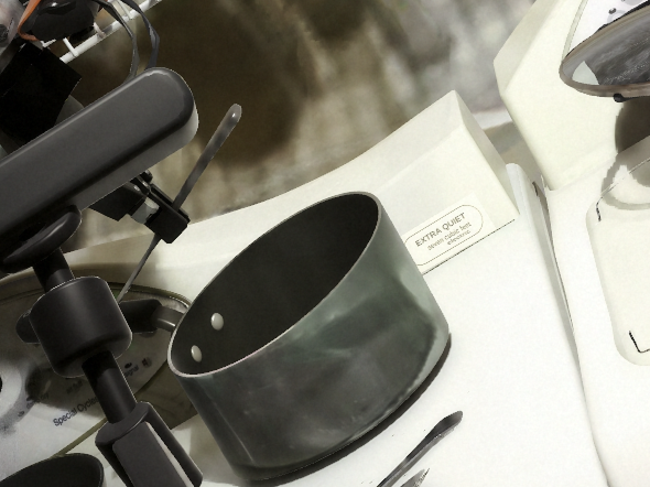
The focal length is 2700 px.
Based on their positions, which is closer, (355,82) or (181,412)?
(181,412)

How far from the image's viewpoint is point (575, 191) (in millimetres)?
1998

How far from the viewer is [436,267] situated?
6.736ft

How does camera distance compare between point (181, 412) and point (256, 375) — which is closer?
point (256, 375)

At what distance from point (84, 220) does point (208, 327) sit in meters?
0.463

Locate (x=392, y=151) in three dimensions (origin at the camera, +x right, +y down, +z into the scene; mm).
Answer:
(53, -72, 2112)

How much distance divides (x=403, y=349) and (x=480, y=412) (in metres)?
0.090

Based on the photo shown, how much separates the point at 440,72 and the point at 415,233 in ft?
1.156

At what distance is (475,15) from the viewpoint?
236.3 centimetres

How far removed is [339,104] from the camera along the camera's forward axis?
7.819ft

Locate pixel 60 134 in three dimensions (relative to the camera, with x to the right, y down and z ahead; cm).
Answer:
(-11.0, -4.5, 112.3)

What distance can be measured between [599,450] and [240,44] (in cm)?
82.0

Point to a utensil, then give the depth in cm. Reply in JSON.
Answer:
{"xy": [230, 118], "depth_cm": 186.2}

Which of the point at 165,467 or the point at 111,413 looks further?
the point at 111,413

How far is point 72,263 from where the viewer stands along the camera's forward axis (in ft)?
6.973

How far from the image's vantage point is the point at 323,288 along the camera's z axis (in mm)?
1994

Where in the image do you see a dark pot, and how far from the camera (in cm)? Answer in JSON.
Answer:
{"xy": [301, 352], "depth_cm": 181.9}

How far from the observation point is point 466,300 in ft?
6.441

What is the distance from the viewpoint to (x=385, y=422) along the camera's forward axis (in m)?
1.865
